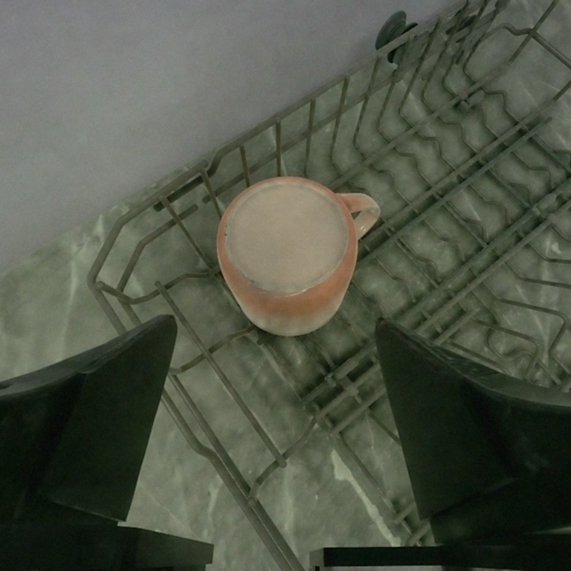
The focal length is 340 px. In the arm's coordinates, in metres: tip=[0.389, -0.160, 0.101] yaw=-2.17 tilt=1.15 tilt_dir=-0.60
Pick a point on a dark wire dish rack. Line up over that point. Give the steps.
Dark wire dish rack: pixel (403, 48)
Where the gripper would land: (279, 342)
Gap right in the picture ≈ 0.089 m
Gap up in the picture ≈ 0.203 m
Picture right, in the arm's axes = (cos(yaw), sin(yaw)) = (cos(-2.17), sin(-2.17)) = (-0.564, -0.826)
Picture up, in the arm's axes = (-sin(yaw), cos(yaw)) = (0.826, -0.564)
Move = gap right × picture right + gap up × picture up = 0.089 × (-0.564, -0.826) + 0.203 × (0.826, -0.564) = (0.117, -0.188) m
Target = tip + move = (0.389, -0.160) + (0.117, -0.188) = (0.506, -0.348) m
Distance to move = √(0.117² + (-0.188)²) = 0.221 m
Already lined up (within 0.02 m)? 0.221 ≥ 0.02, so no
